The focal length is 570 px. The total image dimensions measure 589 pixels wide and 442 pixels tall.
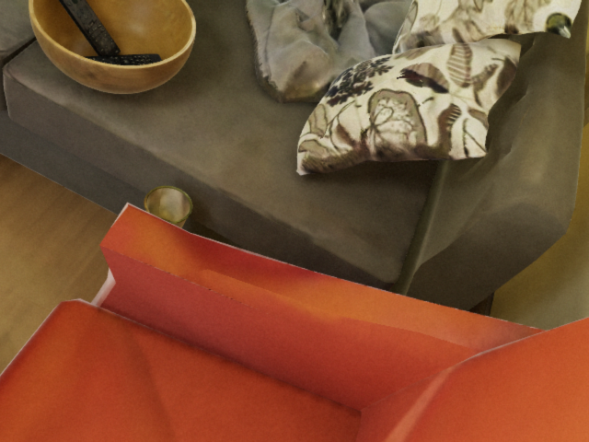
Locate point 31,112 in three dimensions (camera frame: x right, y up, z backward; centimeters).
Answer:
(-49.0, 20.2, -108.9)

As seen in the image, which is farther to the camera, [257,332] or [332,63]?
[332,63]

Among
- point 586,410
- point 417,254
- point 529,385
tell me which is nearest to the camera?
point 586,410

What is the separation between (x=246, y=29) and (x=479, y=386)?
3.148ft

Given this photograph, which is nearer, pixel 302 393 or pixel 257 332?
pixel 257 332

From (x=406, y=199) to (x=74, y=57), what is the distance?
0.649 metres

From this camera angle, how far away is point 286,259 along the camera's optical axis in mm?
1088

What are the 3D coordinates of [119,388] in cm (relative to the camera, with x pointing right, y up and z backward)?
(-22.9, -21.9, -76.0)

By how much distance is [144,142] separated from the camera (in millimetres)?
1042

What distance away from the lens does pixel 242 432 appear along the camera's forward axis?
749 mm

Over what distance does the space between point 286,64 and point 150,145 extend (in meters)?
0.318

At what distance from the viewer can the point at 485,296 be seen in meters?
0.990

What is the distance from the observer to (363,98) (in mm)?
1012

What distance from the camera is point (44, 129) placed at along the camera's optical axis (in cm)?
111.1

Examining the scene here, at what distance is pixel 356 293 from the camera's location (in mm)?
683

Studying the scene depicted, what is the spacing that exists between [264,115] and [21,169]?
67.7 cm

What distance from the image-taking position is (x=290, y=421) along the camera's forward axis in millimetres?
766
